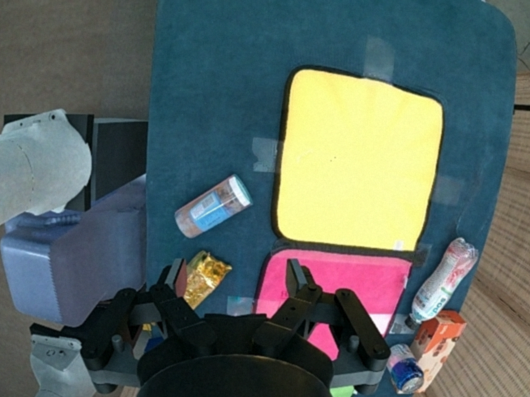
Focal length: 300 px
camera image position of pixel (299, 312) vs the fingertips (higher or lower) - Lower.
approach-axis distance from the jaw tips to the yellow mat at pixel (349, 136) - 27.7 cm.
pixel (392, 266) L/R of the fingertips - Right.
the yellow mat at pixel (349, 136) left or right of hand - Right.
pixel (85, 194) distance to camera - 47.6 cm.
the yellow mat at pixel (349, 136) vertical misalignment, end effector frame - Up 8.4 cm.
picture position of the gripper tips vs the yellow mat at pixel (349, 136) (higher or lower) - Lower.
